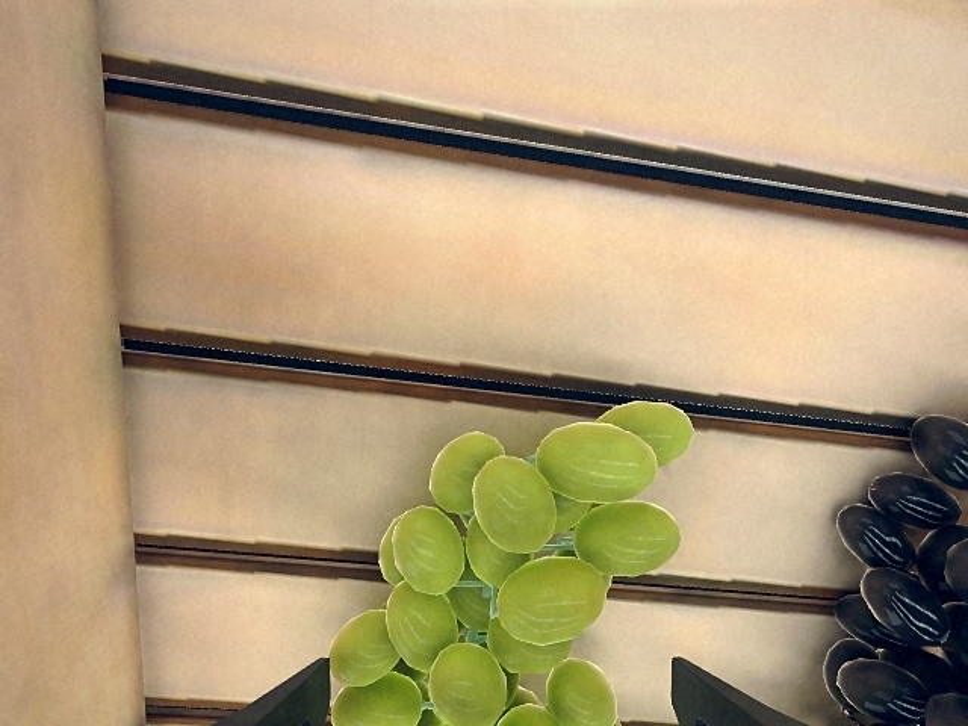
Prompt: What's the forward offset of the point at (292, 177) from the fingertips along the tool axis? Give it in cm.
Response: ~0.6 cm

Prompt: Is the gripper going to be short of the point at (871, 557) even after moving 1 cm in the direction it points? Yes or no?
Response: yes

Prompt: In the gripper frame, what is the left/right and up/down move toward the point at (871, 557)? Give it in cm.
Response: right: 12.9 cm and up: 2.4 cm

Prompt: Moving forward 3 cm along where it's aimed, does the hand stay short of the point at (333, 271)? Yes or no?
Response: no

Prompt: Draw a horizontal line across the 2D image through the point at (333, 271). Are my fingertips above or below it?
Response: below

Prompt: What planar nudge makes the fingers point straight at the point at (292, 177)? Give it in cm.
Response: left: 6.0 cm and up: 14.5 cm

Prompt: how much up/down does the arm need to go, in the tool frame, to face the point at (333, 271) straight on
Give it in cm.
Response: up: 11.9 cm

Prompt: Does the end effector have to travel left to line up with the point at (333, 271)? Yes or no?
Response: yes

